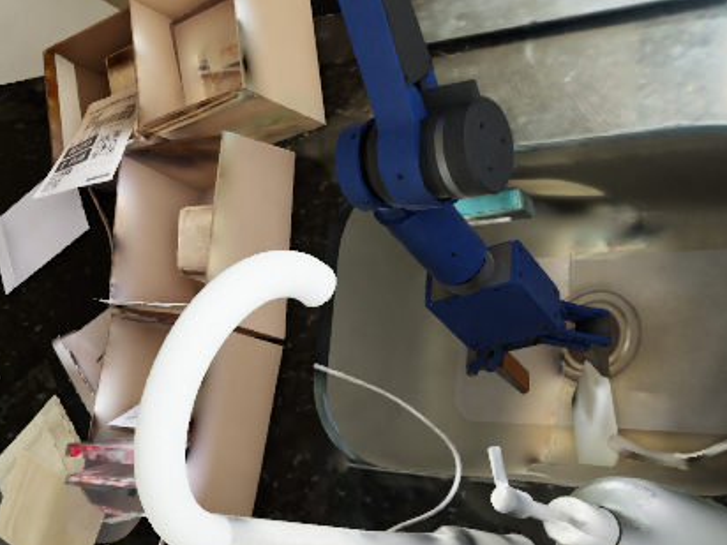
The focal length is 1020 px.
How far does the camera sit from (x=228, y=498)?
929mm

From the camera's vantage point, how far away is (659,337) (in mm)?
973

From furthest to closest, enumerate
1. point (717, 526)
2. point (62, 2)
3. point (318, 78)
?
point (62, 2) > point (318, 78) > point (717, 526)

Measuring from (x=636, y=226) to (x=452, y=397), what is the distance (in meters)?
0.255

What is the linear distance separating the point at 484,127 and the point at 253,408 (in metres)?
0.417

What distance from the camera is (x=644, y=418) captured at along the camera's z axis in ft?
3.149

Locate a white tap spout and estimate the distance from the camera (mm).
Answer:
(209,321), 516 mm

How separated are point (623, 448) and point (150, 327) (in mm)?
468

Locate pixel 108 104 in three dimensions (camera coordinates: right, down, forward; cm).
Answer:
(-26.8, -17.6, 107.2)

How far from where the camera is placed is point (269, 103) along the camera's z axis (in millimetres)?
946

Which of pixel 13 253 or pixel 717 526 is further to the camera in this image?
pixel 13 253

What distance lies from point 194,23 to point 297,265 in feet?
1.817

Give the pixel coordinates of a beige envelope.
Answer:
(32, 533)

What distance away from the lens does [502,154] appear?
66.1cm

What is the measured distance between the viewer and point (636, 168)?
0.930 m

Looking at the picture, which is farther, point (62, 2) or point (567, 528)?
point (62, 2)

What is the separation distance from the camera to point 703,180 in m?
0.933

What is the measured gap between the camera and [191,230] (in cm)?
100.3

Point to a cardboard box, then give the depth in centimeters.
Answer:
(260, 108), 95.6 centimeters

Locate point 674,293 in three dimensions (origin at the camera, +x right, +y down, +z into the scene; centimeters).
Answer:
(29.5, 2.0, 97.3)
